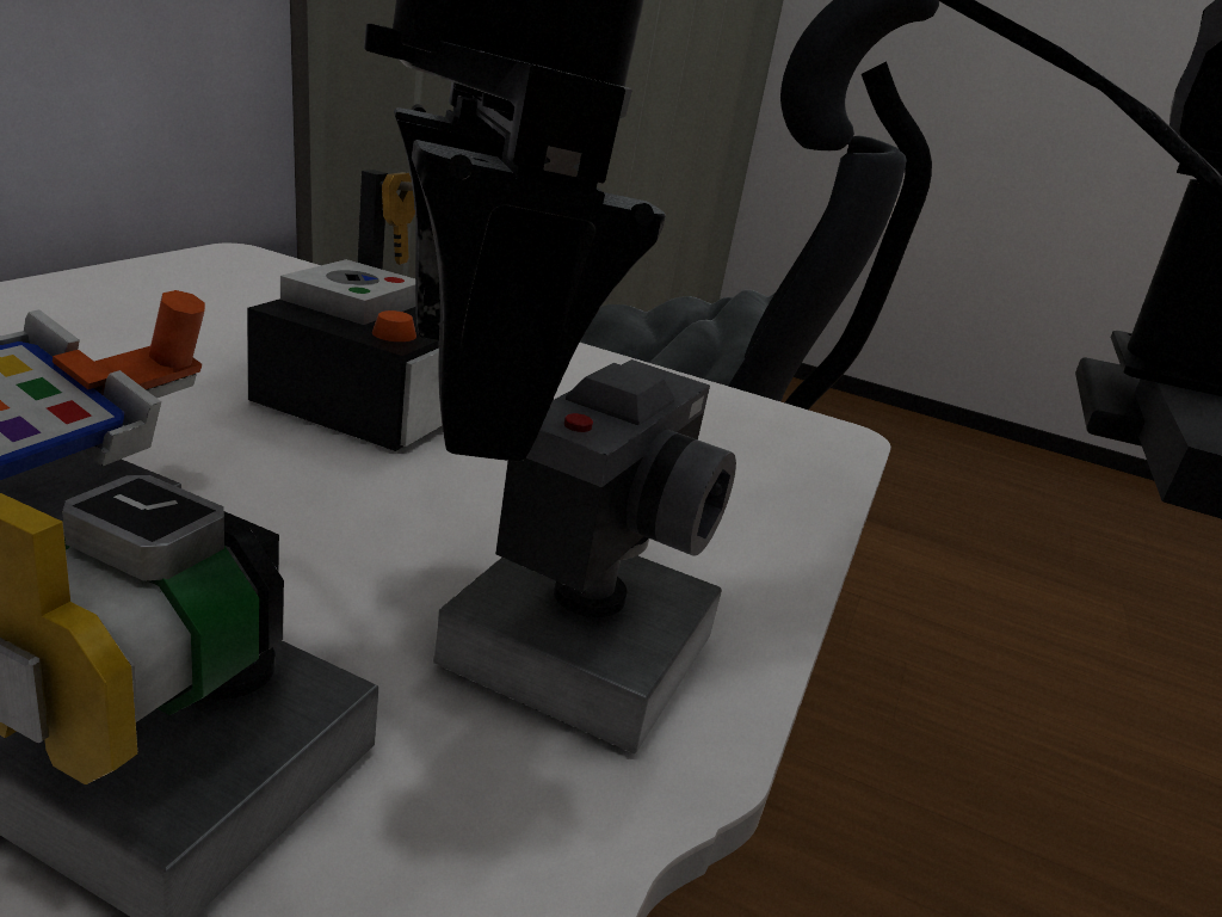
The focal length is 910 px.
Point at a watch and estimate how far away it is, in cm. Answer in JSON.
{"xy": [221, 598], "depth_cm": 23.3}
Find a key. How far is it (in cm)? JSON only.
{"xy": [401, 210], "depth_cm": 55.6}
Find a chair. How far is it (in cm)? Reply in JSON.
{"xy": [724, 332], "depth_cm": 169.5}
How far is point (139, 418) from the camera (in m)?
0.36
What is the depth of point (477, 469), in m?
0.49
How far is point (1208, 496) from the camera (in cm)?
34.8
